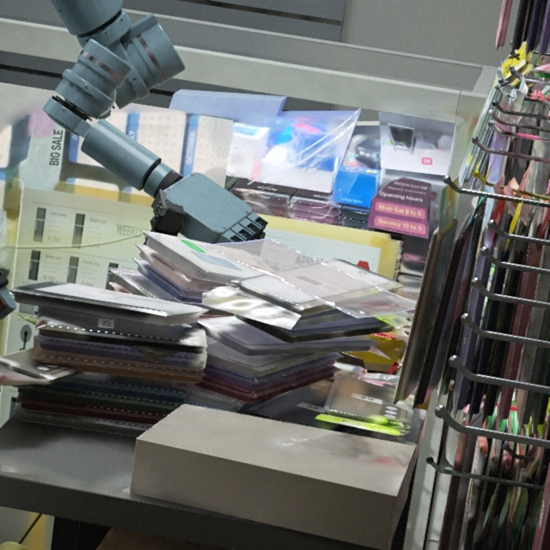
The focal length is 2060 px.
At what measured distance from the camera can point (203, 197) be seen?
246.9 centimetres

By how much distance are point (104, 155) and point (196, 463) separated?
2.341 ft

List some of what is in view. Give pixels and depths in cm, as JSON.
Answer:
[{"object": "packaged case", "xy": [149, 310], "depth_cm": 198.6}, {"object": "clear plastic package", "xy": [294, 261], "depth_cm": 212.8}, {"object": "flat carton", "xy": [265, 479], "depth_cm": 183.4}]

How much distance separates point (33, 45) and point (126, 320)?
155.1 centimetres

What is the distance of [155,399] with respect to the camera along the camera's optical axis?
201.9 cm

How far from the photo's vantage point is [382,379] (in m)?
2.255

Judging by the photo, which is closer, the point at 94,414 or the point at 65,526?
the point at 94,414

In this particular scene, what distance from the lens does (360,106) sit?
3.403 m

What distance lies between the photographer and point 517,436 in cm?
125.7

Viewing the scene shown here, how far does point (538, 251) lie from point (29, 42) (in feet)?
5.633

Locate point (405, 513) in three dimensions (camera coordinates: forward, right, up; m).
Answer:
(2.252, 0.143, -0.261)

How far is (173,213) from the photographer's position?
239.7 centimetres

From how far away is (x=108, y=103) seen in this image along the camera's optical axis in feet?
8.187

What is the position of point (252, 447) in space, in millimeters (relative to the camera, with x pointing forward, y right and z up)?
(1880, -21, -158)

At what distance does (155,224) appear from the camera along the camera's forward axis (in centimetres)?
240.2

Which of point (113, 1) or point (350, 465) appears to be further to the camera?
point (113, 1)

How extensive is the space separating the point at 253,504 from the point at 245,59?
1.675 metres
